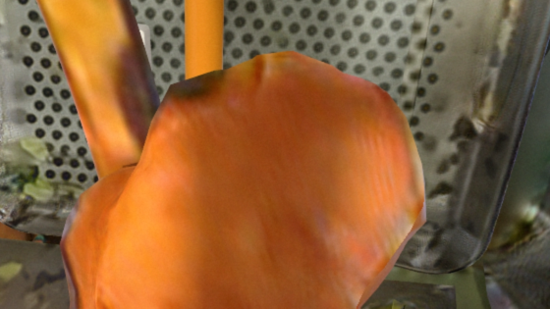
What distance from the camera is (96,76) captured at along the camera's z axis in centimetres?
8.5

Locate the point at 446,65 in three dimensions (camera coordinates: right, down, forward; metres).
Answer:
(0.095, -0.049, 0.340)

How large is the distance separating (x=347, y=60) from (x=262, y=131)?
0.921 feet

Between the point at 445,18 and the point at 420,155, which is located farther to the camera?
the point at 420,155

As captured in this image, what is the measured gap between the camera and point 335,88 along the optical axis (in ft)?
0.239

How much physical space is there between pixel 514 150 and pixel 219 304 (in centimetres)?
29.1

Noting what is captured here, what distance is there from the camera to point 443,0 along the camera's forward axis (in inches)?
12.87

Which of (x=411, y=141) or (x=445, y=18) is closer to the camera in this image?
(x=411, y=141)

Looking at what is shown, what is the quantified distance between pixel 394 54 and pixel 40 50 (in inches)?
7.87

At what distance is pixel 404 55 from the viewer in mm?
341

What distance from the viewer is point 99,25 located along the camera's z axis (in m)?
0.083

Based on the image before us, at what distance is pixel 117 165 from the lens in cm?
9.0

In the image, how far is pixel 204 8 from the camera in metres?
0.316

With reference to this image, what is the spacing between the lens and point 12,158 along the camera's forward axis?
0.377 metres

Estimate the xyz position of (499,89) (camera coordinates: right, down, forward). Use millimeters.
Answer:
(122, -35, 335)

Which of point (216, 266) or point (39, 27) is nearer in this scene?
point (216, 266)

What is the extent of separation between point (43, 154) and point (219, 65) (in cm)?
12.9

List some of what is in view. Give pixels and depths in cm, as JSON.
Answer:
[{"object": "perforated metal tray", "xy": [407, 92], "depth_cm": 34.9}]
